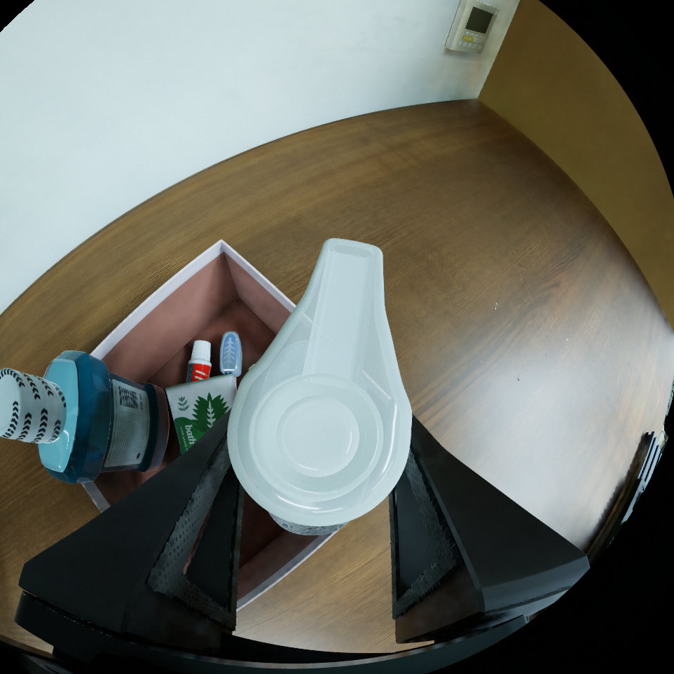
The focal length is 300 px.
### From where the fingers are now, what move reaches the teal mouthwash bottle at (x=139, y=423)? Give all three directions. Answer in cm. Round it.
Left: 13 cm, down: 7 cm and forward: 6 cm.

